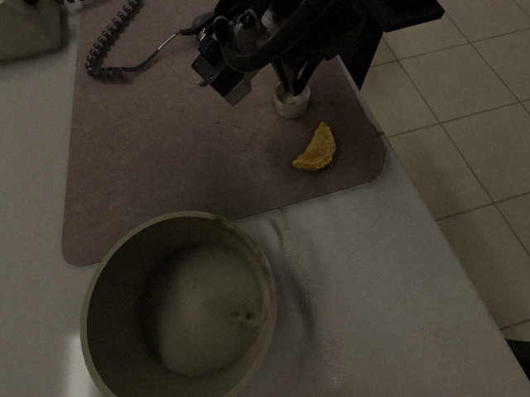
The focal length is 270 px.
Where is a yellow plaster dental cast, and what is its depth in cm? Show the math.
Pixel: (315, 161)
Edge pixels: (306, 169), (332, 133)
Size in the image = sqrt((332 - 306)^2 + (169 - 133)^2) = 44 px
Actual size ≈ 5.3 cm
Distance from the camera = focal length * actual size / size in the image = 270 * 5.3 / 44 = 32.5 cm
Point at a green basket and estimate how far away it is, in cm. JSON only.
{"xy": [144, 306], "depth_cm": 27.8}
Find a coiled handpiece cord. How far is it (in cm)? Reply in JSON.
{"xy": [117, 74], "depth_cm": 37.8}
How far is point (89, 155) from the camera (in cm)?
34.8
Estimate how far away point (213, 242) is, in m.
0.29
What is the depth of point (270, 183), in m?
0.33
